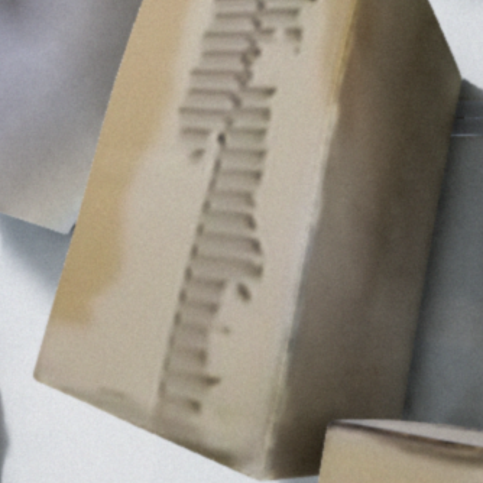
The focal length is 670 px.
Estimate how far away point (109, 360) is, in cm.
22.7
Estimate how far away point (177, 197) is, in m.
0.234
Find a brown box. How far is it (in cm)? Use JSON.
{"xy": [204, 200], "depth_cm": 22.9}
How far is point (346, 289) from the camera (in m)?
0.235
